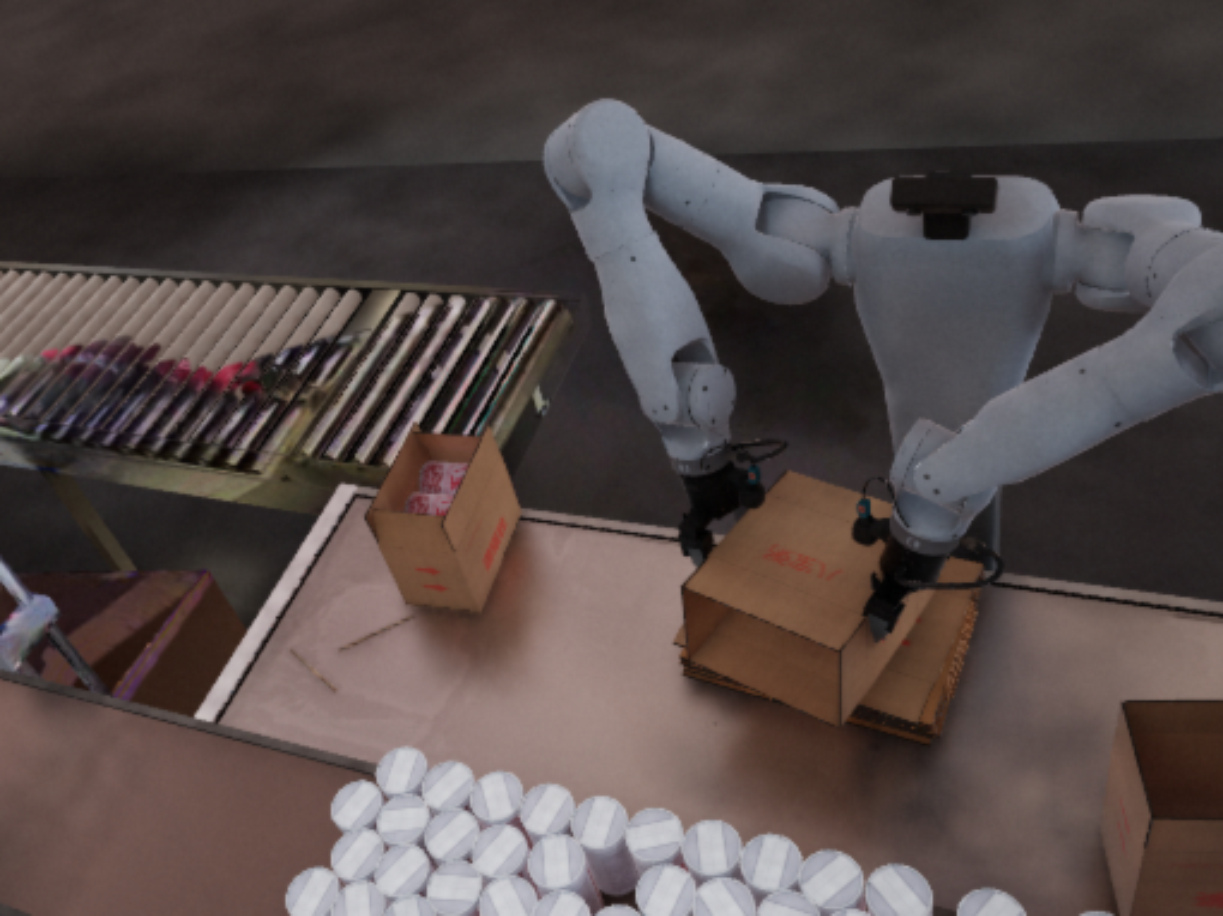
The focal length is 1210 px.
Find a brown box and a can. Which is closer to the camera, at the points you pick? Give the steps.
Brown box: at (464, 569), depth ≈ 177.9 cm
Can: at (368, 802), depth ≈ 148.8 cm
Compare the depths: 148.8 < 177.9
Closer: can
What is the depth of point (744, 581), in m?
1.458
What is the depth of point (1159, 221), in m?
1.277
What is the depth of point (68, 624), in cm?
281.8
